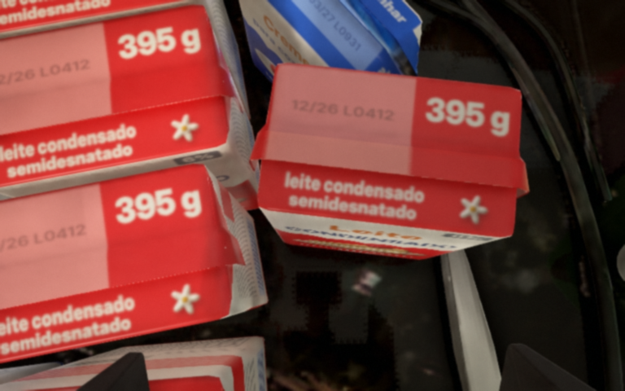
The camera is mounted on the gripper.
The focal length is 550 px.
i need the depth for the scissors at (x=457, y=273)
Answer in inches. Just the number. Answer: 9.4
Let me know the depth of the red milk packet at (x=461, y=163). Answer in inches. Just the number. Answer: 5.5
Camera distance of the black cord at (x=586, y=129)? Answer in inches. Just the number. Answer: 10.0
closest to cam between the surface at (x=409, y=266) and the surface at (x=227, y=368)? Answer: surface at (x=227, y=368)
